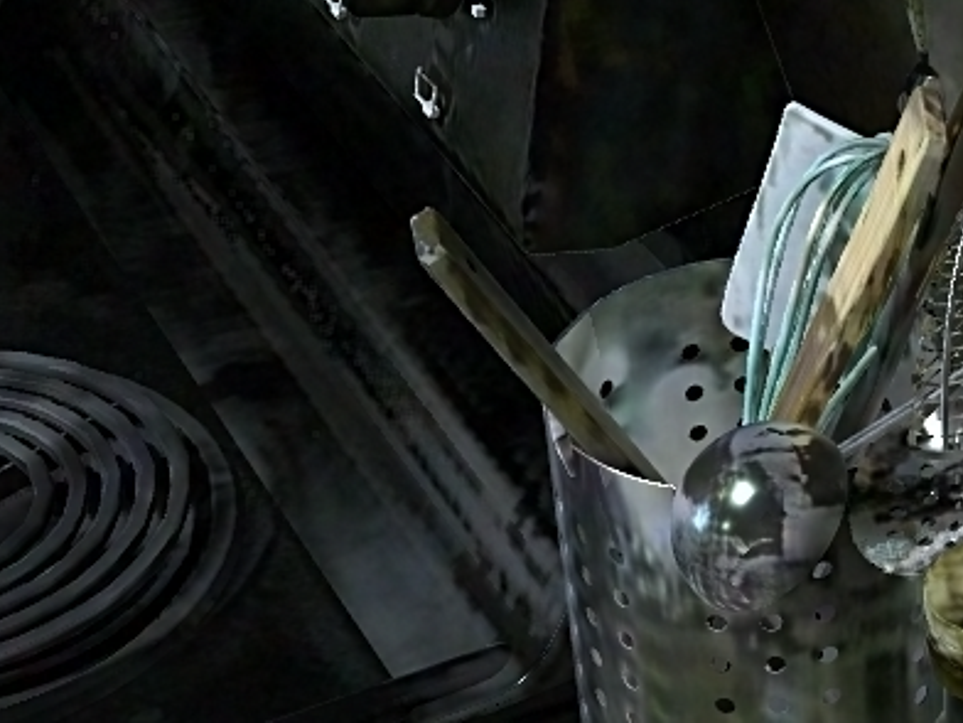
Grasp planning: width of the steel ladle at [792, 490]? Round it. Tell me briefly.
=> Edge to edge, the steel ladle at [792, 490] spans 5 cm.
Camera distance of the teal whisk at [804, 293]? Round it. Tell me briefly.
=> In this image, the depth of the teal whisk at [804, 293] is roughly 111 cm.
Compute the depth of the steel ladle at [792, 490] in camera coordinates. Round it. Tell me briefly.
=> The steel ladle at [792, 490] sits 99 cm from the camera.
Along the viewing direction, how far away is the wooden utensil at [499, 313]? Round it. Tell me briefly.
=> The distance between the lens and the wooden utensil at [499, 313] is 103 cm.
